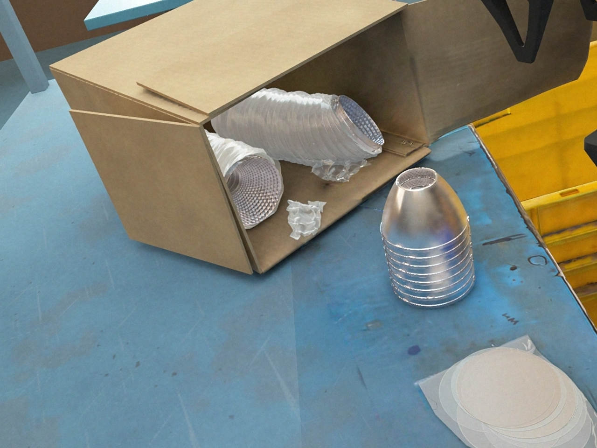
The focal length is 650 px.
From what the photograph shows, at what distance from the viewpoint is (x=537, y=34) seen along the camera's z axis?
0.492 meters

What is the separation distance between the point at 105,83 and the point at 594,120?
0.909m

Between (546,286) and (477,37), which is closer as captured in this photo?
(546,286)

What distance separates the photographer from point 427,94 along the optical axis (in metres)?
0.688

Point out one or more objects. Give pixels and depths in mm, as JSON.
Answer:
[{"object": "thin round discs", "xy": [527, 402], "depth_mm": 420}, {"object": "lamp reflector", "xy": [406, 215], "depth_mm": 493}]

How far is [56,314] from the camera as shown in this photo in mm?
646

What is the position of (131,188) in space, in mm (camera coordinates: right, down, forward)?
(-163, -34, 633)

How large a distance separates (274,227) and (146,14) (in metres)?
1.185

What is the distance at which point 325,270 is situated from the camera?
0.603 meters

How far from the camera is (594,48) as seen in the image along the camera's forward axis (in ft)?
3.657

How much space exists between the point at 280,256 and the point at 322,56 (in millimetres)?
284

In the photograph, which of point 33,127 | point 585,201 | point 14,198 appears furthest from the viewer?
point 33,127

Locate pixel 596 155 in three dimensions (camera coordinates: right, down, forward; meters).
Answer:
(0.177, -0.041, 0.385)

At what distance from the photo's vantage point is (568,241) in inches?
33.32

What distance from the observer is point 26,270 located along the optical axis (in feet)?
2.390

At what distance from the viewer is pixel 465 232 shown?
0.504 metres

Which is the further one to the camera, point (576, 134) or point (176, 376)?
point (576, 134)

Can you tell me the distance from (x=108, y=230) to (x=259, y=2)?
0.320m
